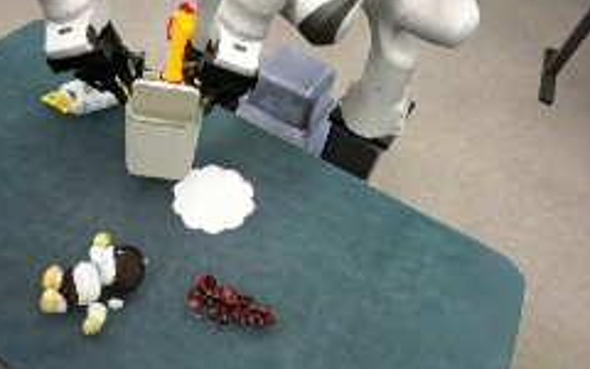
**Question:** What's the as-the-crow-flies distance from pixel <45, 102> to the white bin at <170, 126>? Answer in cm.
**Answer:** Roughly 46.3 cm

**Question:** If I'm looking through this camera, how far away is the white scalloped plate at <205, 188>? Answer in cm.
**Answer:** Roughly 96.6 cm

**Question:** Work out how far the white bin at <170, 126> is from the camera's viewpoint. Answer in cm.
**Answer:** Roughly 79.6 cm

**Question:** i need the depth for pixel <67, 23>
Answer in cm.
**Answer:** Roughly 62.5 cm

